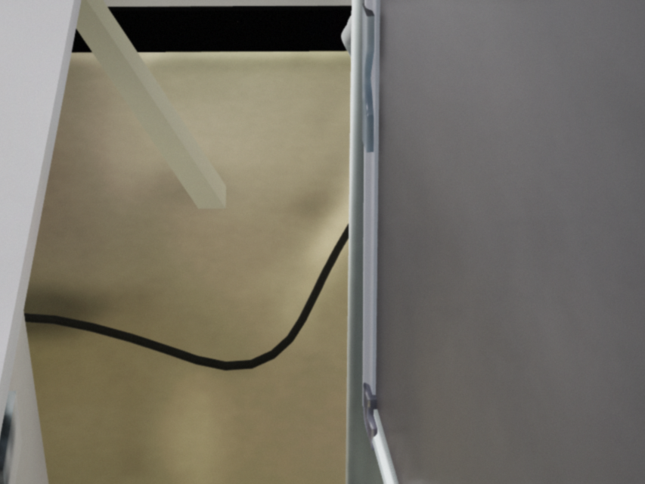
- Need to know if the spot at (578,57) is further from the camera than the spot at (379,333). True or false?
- false
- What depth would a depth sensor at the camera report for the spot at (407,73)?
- 931mm
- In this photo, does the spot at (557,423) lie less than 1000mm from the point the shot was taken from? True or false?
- true
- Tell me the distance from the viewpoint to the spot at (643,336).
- 577mm
